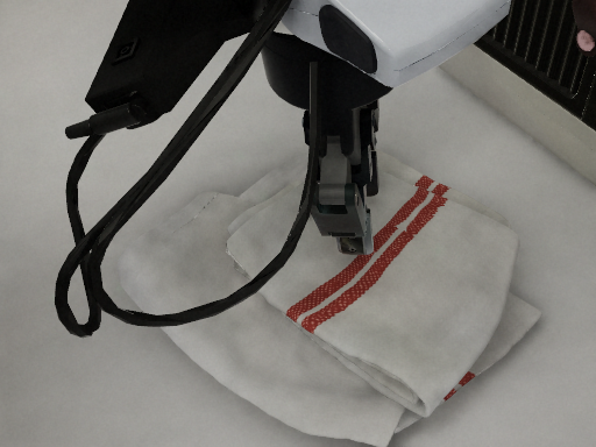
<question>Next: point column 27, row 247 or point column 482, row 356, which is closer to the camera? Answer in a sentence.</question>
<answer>I'd say point column 482, row 356.</answer>
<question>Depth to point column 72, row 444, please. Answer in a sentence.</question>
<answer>It's about 48.2 cm away.</answer>
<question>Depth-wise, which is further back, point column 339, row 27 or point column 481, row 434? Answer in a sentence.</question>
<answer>Point column 481, row 434, it's more distant.</answer>
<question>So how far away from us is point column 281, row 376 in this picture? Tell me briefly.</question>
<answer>Approximately 47.9 cm.</answer>
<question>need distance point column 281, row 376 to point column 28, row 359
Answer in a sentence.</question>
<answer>My estimate is 17.6 cm.</answer>
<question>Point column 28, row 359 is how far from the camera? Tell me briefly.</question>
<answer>Estimated at 52.3 cm.</answer>
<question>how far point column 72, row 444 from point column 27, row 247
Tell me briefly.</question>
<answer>Estimated: 17.0 cm.</answer>
